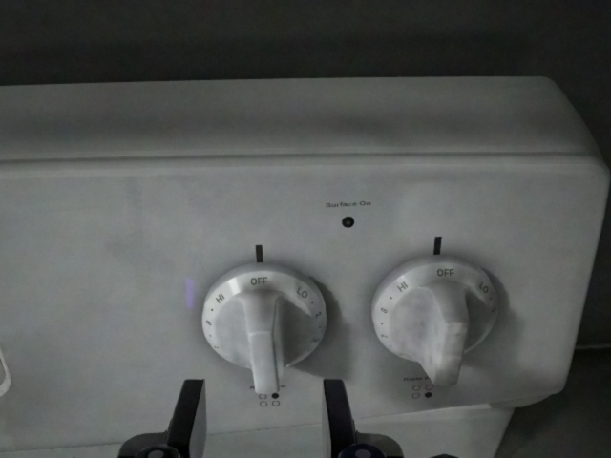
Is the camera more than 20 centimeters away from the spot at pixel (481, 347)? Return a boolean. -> true
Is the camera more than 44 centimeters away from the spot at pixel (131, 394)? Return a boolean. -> false
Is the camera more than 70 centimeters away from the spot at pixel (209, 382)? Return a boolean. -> false
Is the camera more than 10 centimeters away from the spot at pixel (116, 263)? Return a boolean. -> true
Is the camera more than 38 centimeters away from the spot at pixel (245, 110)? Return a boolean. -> false
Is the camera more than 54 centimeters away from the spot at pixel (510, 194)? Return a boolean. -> false
